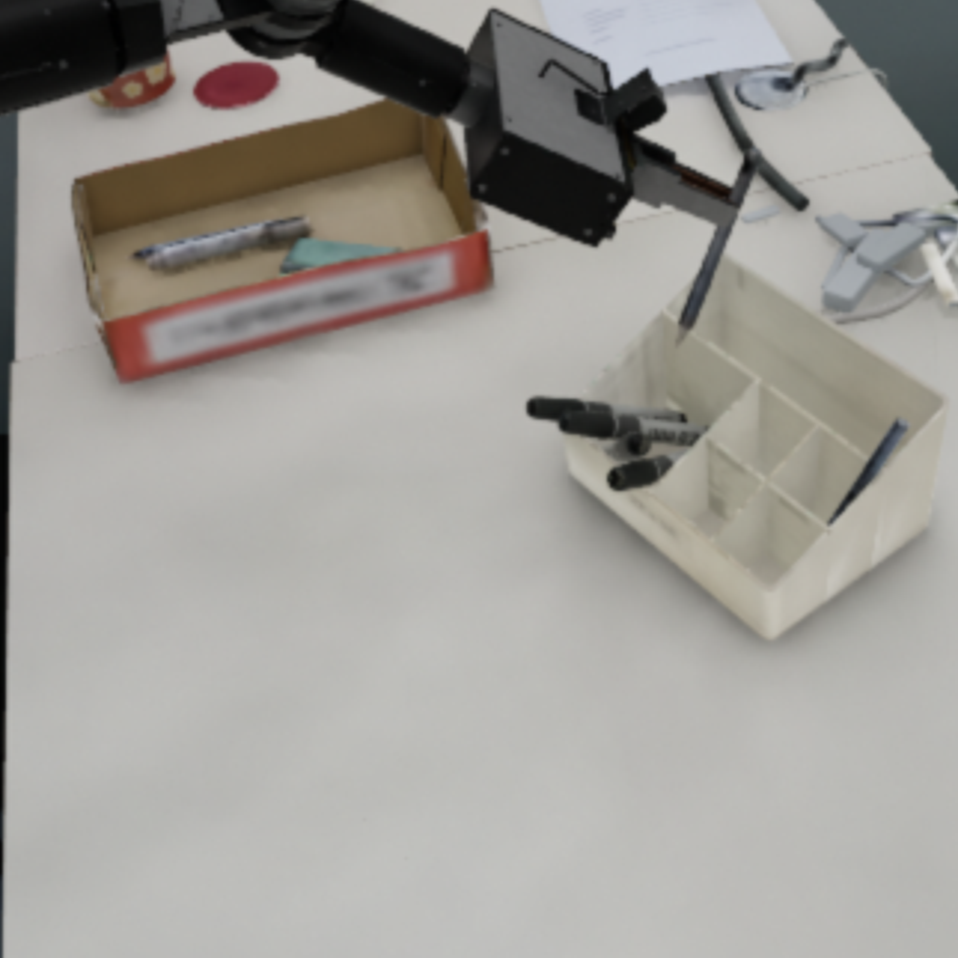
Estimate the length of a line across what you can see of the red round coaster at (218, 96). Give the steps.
True size ≈ 9.1 cm
Edges: (193, 91), (279, 79)
Size in the image = √((279 − 193)² + (91 − 79)²) = 87 px
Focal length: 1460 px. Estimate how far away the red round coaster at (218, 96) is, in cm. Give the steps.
Depth = focal length × true size / size in the image = 1460 × 9.1 / 87 = 152.7 cm
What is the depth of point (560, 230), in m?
0.829
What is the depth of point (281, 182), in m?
1.385
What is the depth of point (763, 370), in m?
1.108
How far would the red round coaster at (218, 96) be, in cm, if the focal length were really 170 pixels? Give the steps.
Depth = focal length × true size / size in the image = 170 × 9.1 / 87 = 17.8 cm
